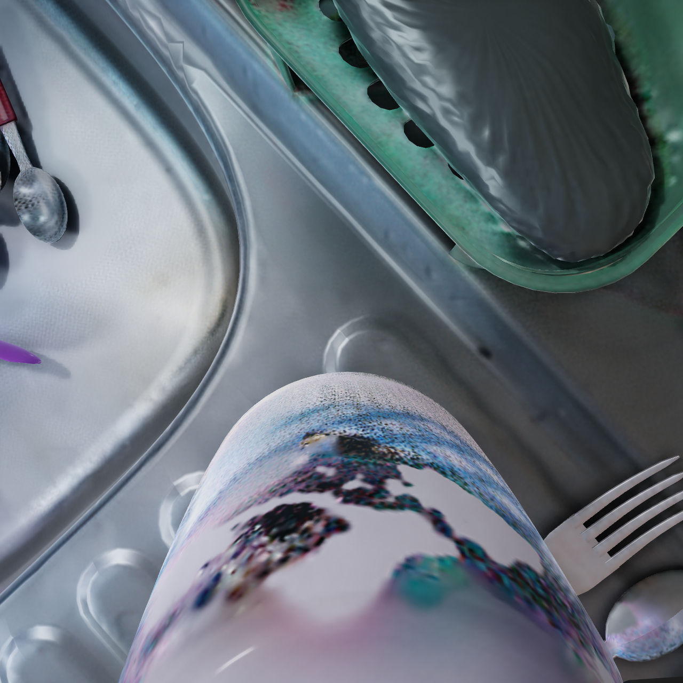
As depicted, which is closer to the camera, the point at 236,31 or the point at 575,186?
the point at 575,186

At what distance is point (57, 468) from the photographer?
363 millimetres

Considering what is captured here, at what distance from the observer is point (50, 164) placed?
364mm

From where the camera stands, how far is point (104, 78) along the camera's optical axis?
1.172 feet

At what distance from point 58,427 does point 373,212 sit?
226 mm

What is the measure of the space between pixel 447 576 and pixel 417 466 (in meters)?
0.032

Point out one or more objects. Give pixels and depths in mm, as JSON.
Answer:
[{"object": "fork", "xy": [570, 542], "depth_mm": 236}]

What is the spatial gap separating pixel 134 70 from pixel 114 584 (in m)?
0.247

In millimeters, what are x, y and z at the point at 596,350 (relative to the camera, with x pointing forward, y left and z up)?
(228, -87, -3)

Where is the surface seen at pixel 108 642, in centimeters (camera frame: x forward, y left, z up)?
(25.4, 8.9, -11.5)

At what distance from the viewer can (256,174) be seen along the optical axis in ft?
0.828

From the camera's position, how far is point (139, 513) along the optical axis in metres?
0.255

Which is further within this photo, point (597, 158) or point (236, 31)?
point (236, 31)

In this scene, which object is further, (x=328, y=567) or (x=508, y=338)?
(x=508, y=338)

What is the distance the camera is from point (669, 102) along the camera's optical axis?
191mm

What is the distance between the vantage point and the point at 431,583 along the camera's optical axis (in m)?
0.067

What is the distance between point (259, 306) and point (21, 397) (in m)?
0.188

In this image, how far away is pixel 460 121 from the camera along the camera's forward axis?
17.0 cm
